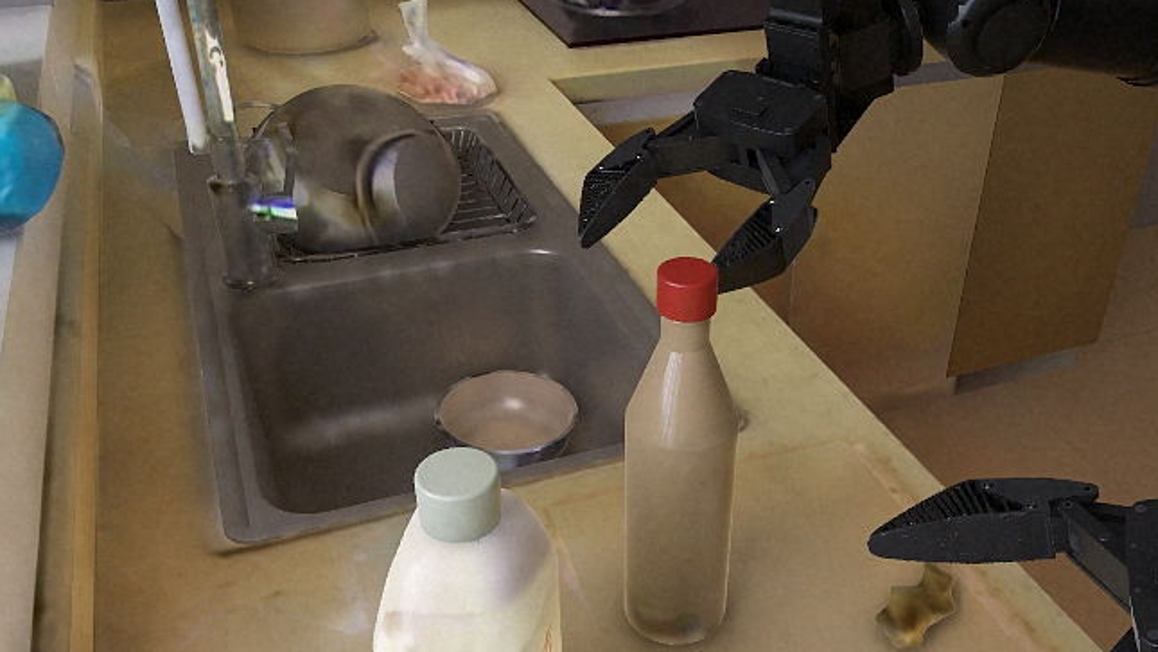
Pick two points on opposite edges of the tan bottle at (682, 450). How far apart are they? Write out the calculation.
Actual size ≈ 6.2 cm
Opposite edges: (625, 450), (737, 450)
Apparent size = 737 − 625 = 112 px
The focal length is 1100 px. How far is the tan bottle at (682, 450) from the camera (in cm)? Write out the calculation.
Depth = focal length × actual size ÷ apparent size = 1100 × 6.2 ÷ 112 = 60.9 cm
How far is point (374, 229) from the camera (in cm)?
110.7
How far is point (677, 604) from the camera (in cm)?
64.8
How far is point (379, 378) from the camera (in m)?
1.107
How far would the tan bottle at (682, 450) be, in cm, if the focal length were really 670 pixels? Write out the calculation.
Depth = focal length × actual size ÷ apparent size = 670 × 6.2 ÷ 112 = 37.1 cm
